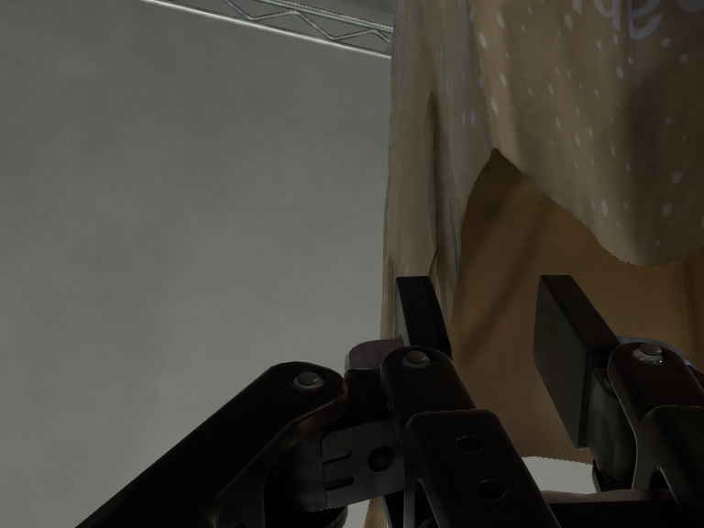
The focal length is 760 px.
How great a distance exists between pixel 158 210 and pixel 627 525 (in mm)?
605

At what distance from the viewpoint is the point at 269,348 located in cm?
62.0

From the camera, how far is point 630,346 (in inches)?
5.05

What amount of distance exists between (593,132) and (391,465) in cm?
11.4

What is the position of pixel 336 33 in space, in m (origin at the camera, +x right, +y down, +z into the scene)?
(-0.016, -0.238, 0.783)

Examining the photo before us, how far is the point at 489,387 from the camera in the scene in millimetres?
403

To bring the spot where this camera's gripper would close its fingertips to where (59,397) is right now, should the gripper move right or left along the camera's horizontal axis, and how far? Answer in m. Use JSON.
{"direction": "left", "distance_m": 0.249}

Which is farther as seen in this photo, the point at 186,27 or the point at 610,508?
the point at 186,27

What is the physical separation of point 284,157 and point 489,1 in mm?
558

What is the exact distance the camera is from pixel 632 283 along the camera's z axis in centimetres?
42.7

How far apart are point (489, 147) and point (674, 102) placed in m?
0.10

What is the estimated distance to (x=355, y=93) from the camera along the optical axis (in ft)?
2.47

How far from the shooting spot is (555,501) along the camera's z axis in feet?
0.32

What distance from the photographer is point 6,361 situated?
57.7 centimetres

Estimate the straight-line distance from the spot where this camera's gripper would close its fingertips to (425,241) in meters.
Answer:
0.08

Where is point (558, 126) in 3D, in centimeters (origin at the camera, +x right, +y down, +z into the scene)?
(4.7, -3.1, 17.2)

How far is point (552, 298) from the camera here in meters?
0.16

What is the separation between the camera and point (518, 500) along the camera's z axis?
85 millimetres

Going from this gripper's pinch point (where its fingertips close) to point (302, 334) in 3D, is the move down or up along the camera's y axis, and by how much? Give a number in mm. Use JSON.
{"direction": "down", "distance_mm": 47}

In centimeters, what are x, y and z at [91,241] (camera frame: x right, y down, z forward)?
(-21.7, -1.9, 63.2)

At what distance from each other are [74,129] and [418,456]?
64.9cm

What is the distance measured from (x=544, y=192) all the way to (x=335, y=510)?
0.253ft

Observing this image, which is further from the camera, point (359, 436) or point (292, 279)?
point (292, 279)

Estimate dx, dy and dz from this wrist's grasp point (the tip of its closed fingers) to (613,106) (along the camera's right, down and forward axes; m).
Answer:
(0.044, -0.055, 0.039)

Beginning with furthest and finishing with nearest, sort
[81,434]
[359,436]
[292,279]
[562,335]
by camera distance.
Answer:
[292,279] > [81,434] > [562,335] > [359,436]

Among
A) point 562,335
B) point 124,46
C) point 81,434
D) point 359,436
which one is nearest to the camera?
point 359,436

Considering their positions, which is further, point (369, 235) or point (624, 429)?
point (369, 235)
